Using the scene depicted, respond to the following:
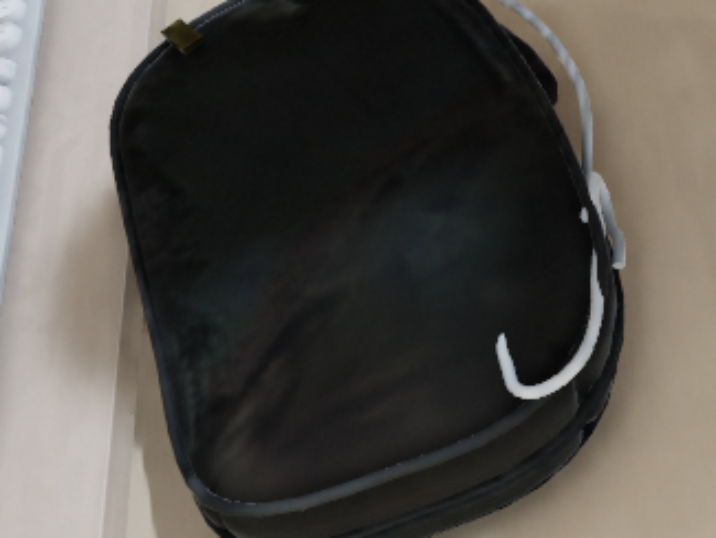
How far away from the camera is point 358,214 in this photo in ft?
1.26

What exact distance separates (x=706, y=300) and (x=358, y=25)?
0.519 feet

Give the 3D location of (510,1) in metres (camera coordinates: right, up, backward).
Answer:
(0.055, 0.097, -0.442)

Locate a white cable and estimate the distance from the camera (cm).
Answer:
(609, 219), 38.4 cm

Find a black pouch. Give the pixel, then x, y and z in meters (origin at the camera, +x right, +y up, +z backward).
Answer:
(342, 433), at (-0.004, -0.048, -0.354)

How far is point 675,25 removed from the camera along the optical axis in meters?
0.47

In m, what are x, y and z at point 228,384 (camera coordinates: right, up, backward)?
(-0.040, -0.035, -0.373)

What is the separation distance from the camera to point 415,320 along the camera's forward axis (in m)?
0.36

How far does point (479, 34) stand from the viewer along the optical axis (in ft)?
1.40

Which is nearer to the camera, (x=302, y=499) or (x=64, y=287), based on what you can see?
(x=302, y=499)

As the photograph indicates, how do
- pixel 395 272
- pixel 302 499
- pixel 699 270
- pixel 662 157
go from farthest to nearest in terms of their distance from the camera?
pixel 662 157
pixel 699 270
pixel 395 272
pixel 302 499

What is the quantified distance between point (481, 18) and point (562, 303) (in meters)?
0.13

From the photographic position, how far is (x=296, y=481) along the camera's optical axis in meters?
0.35

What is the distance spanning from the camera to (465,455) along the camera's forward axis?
352mm

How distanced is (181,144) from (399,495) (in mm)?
157

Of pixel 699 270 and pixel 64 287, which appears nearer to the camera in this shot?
pixel 699 270

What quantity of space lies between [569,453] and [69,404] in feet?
0.61

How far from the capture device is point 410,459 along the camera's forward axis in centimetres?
34.9

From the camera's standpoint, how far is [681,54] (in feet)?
1.51
